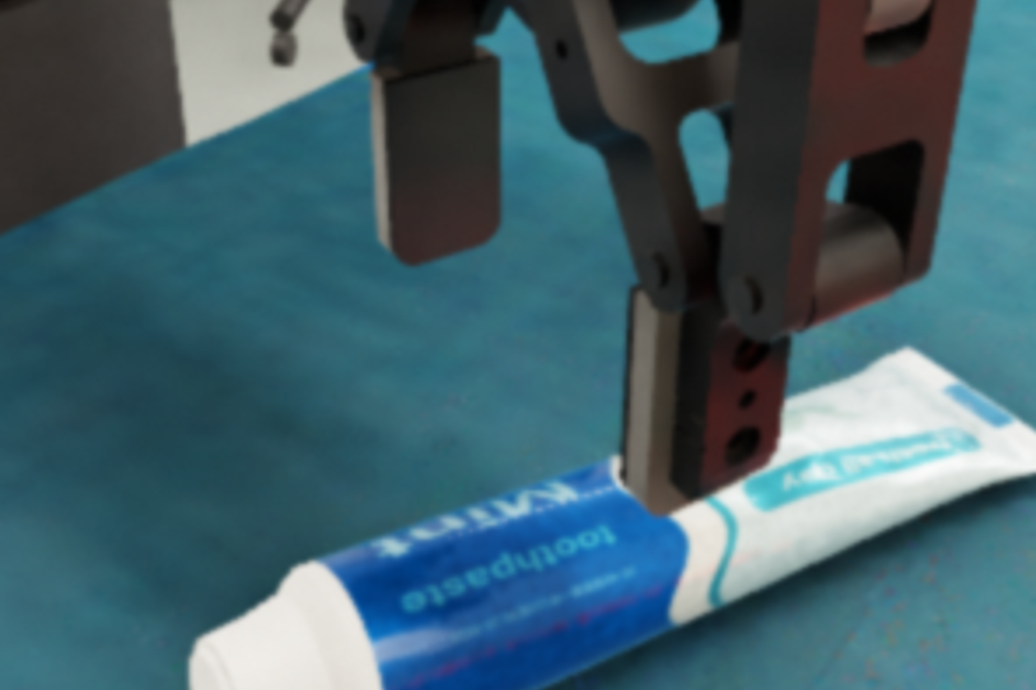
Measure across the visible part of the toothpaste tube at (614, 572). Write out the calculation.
Physical size ≈ 3.4 cm
Edges: (570, 470), (644, 640)
Size in pixels = √((644 − 570)² + (640 − 470)²) = 185 px
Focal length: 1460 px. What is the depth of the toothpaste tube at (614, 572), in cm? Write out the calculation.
Distance = focal length × physical size ÷ size in pixels = 1460 × 3.4 ÷ 185 = 26.8 cm
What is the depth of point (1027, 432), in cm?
33.3
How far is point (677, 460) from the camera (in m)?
0.205
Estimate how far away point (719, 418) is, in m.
0.197
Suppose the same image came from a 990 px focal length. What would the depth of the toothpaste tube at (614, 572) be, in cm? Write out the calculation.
Distance = focal length × physical size ÷ size in pixels = 990 × 3.4 ÷ 185 = 18.2 cm
